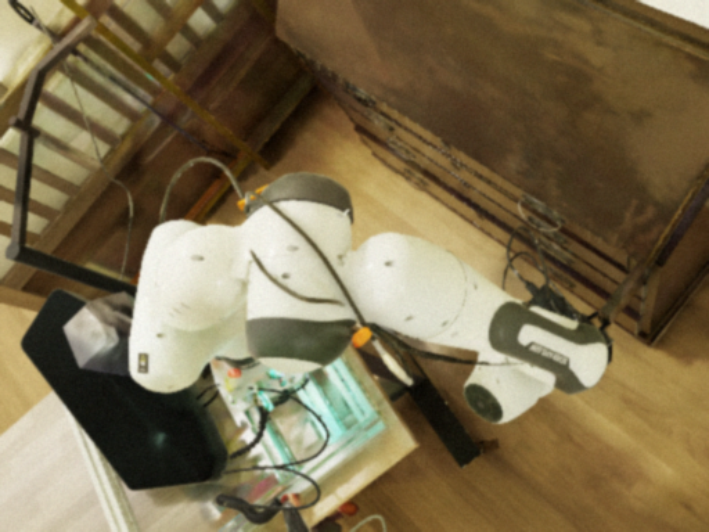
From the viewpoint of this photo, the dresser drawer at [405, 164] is 1.84 m away.
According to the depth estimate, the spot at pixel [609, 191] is 1.04 m from the camera.
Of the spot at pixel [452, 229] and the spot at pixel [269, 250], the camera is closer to the spot at pixel [269, 250].
